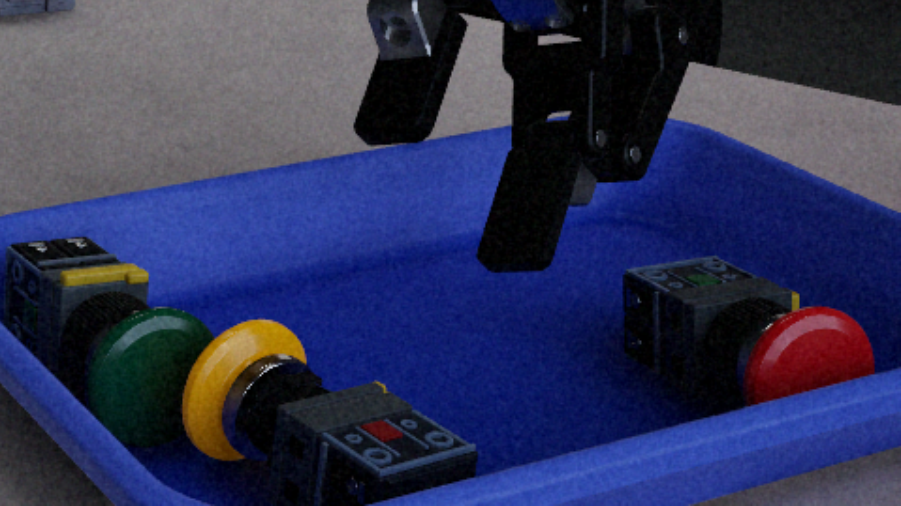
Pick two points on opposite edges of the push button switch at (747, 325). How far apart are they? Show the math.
True size ~ 3.6 cm
Edges: (717, 394), (768, 280)
Size in the image = sqrt((768 - 717)**2 + (394 - 280)**2) = 125 px
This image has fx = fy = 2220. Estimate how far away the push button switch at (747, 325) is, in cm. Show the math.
Distance = focal length * true size / size in the image = 2220 * 3.6 / 125 = 63.9 cm
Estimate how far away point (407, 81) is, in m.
0.57
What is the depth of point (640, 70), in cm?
65.7
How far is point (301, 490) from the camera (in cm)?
54.4
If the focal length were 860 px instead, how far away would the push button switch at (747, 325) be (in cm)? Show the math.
Distance = focal length * true size / size in the image = 860 * 3.6 / 125 = 24.8 cm
